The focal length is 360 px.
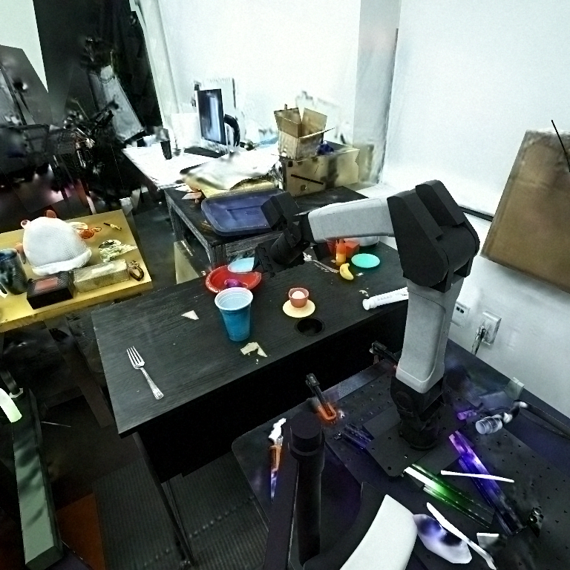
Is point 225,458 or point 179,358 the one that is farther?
point 225,458

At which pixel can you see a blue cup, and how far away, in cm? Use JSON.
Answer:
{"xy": [233, 320], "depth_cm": 91.2}

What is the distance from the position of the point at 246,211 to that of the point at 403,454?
1.03m

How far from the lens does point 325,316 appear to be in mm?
1036

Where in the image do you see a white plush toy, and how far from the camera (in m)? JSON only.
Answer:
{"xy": [44, 245], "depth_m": 1.145}

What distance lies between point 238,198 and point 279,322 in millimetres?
646

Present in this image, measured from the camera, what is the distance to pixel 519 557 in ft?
1.70

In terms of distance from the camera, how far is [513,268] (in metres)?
1.21

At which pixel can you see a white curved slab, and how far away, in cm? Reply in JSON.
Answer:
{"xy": [387, 522], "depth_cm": 49.5}

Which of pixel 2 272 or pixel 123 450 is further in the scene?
pixel 123 450

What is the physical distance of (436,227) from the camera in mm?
444

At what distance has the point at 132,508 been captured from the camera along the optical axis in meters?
1.33

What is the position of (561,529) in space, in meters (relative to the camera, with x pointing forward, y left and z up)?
(0.545, -0.422, -0.373)

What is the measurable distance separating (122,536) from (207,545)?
0.31 metres

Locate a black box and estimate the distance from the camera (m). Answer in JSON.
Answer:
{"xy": [41, 291], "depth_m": 1.090}

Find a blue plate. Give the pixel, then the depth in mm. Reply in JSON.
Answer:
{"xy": [249, 262], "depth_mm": 945}

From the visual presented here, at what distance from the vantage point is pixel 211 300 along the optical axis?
1.13 meters

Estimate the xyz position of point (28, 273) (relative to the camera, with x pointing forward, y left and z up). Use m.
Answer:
(1.273, 0.915, 0.041)

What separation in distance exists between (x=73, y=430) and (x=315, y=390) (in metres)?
1.41

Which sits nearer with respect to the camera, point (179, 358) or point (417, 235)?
point (417, 235)

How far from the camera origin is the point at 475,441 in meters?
0.67

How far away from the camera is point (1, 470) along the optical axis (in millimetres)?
1085
